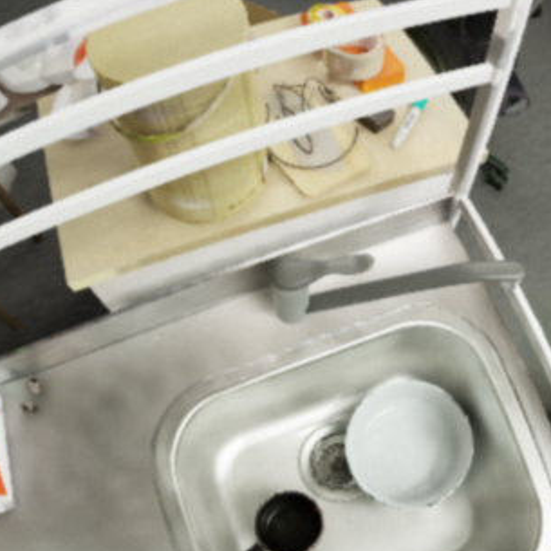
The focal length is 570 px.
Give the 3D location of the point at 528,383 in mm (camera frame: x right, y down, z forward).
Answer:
(326, 128, 674)

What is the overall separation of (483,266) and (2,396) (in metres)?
0.63

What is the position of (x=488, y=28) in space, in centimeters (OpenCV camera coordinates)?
(50.0, -56.7, 117.5)

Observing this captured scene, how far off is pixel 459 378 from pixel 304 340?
23.9cm

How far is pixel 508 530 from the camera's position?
2.251 feet

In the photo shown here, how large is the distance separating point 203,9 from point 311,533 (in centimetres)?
68.2

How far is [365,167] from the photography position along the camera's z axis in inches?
31.73

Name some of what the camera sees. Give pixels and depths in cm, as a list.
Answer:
- pale blue bowl [418, 466]: 76.7 cm
- faucet [340, 297]: 68.2 cm
- cup [298, 535]: 73.8 cm
- small cutting board [308, 177]: 80.2 cm

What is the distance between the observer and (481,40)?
1.23 meters

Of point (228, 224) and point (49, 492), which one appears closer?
point (49, 492)

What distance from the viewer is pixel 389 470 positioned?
76.8 centimetres

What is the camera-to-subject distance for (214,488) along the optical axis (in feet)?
2.52

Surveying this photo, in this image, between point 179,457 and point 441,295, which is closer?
point 179,457

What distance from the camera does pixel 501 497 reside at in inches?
28.22

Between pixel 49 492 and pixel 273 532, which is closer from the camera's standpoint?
pixel 49 492

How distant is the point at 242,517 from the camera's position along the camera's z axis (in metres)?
0.76

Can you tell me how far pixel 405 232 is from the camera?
30.15 inches

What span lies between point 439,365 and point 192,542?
42.4 centimetres
